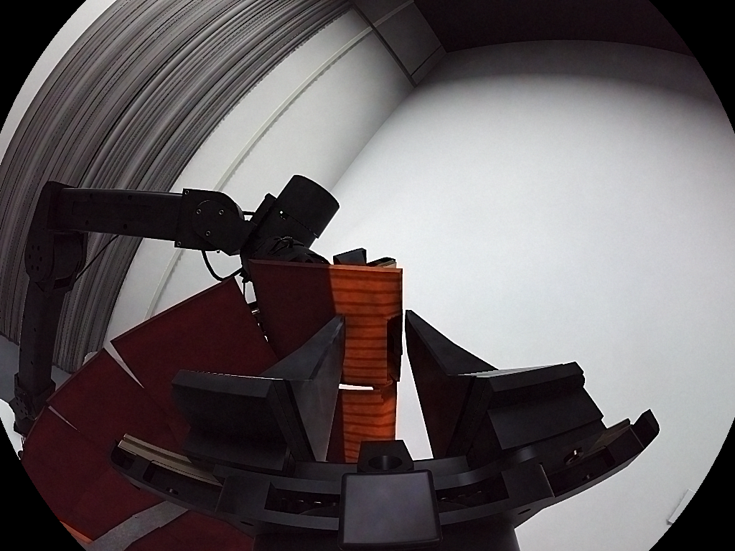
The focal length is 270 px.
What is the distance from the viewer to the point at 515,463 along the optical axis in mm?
39

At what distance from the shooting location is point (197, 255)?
3.886 ft

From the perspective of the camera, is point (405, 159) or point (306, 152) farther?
point (306, 152)

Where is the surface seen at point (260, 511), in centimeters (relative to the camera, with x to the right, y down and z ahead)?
(-1.5, 3.4, 2.6)

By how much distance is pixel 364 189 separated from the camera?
134.2cm

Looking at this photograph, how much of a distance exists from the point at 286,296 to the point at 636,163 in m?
1.089

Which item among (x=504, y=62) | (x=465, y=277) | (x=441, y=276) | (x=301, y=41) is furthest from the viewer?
(x=504, y=62)

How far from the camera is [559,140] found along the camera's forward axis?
75.9 centimetres

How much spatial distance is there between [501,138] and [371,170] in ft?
2.298

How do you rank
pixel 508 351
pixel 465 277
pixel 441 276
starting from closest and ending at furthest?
pixel 508 351 → pixel 465 277 → pixel 441 276

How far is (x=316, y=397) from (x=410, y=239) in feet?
3.126

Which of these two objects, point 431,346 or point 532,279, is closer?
point 431,346

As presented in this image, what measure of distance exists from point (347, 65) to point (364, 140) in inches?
19.95

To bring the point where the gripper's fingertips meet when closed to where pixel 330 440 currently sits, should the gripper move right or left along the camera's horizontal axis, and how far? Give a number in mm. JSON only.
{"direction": "left", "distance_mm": 28}

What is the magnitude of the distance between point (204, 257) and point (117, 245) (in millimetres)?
1148

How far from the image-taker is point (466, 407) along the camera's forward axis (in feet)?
0.201

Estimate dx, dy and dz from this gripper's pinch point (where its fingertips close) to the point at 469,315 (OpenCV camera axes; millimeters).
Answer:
(287, 90, 601)

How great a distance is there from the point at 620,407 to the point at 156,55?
203.9 centimetres

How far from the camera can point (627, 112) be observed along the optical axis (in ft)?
1.905

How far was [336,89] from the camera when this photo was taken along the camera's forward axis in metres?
1.314

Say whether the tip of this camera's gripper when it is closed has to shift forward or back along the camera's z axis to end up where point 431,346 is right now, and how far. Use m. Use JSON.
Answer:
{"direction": "back", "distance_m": 0.039}

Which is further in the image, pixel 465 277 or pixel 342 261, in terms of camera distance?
pixel 465 277

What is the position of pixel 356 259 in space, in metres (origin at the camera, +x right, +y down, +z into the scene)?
(-0.008, -0.011, 0.191)

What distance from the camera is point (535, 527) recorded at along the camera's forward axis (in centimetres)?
34.6

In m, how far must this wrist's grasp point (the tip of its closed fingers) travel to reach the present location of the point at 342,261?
0.068

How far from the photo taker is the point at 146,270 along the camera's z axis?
1024 millimetres

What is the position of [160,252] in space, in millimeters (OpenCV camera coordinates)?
(-1008, -114, 1052)
